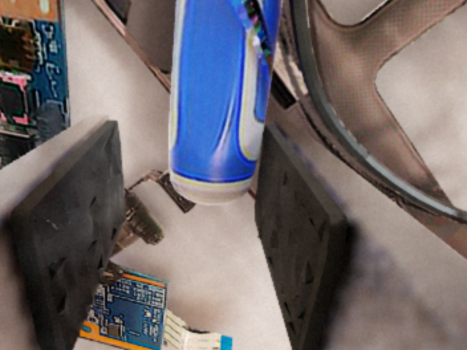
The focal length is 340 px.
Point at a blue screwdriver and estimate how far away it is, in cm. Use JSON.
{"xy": [246, 11], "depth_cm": 5.9}
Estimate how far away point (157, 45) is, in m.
0.08
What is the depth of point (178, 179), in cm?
7.7
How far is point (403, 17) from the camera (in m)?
0.07
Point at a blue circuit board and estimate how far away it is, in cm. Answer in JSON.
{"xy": [24, 116], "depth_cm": 9.9}
